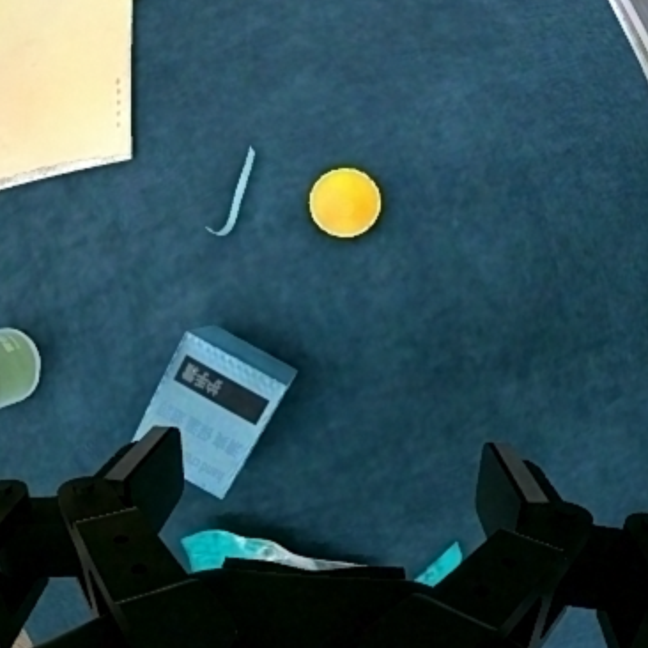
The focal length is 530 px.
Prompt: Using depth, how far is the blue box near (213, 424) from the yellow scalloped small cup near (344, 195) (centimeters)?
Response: ~18.1 cm

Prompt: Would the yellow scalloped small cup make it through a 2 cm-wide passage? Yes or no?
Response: No.

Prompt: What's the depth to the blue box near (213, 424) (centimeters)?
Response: Around 31.4 cm.

